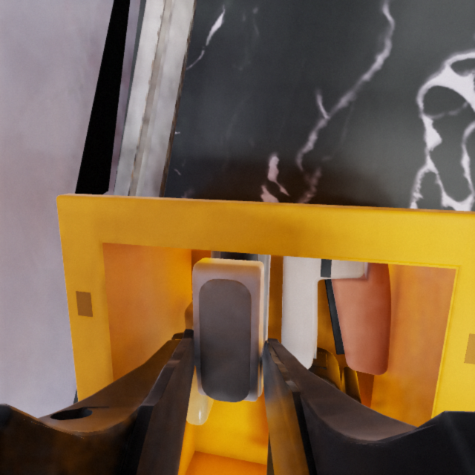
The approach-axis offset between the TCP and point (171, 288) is 27 millimeters.
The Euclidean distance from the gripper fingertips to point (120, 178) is 130 millimeters.
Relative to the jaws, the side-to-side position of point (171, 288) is 26 millimeters to the left.
